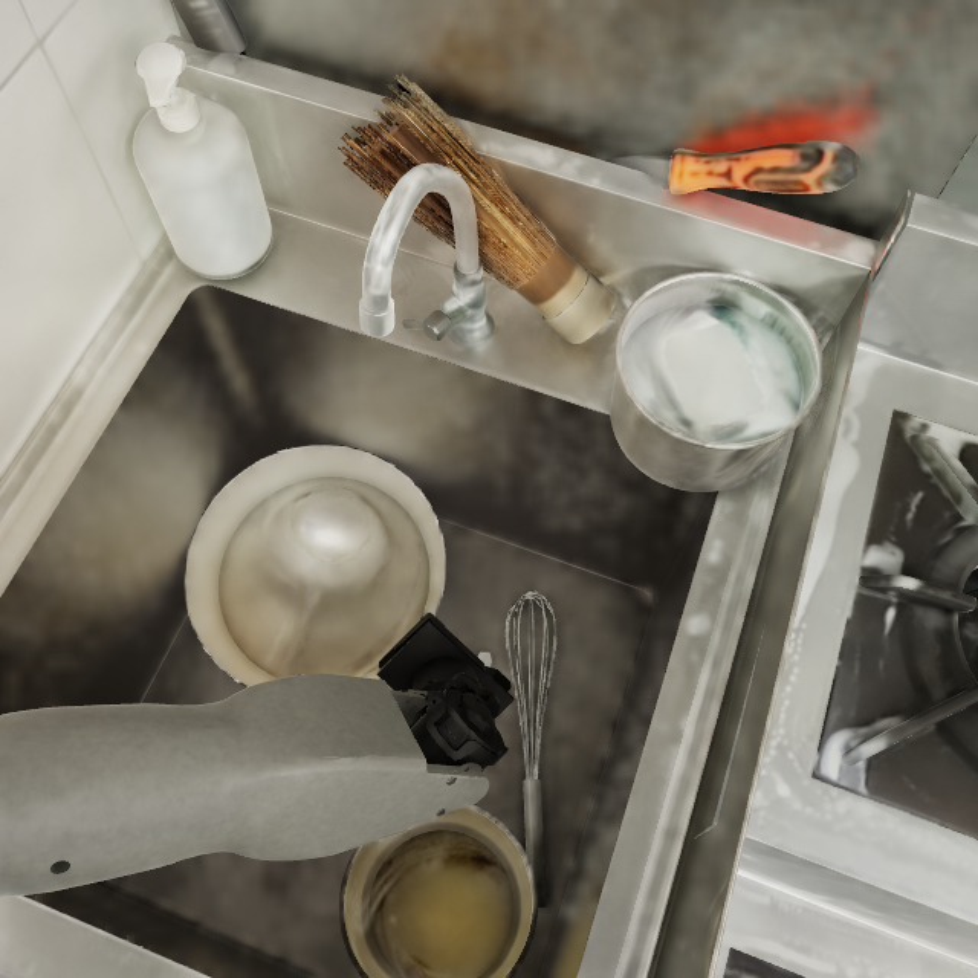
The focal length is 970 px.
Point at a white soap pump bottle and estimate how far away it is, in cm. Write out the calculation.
Pixel: (229, 223)
Edge pixels: (154, 204), (258, 174)
Span in the image = √((258 − 154)² + (204 − 174)²) = 108 px
True span ≈ 9.0 cm
Depth = focal length × true span / span in the image = 970 × 9.0 / 108 = 80.8 cm
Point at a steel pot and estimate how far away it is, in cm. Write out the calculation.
Pixel: (711, 408)
Edge pixels: (630, 461), (778, 292)
Span in the image = √((778 − 630)² + (461 − 292)²) = 225 px
True span ≈ 17.9 cm
Depth = focal length × true span / span in the image = 970 × 17.9 / 225 = 77.2 cm
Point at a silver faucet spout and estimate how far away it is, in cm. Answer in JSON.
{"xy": [373, 286], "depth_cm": 61.3}
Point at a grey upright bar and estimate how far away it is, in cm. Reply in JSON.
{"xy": [200, 17], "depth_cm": 77.2}
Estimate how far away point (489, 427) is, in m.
0.94
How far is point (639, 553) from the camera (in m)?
1.06
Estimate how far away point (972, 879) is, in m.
0.62
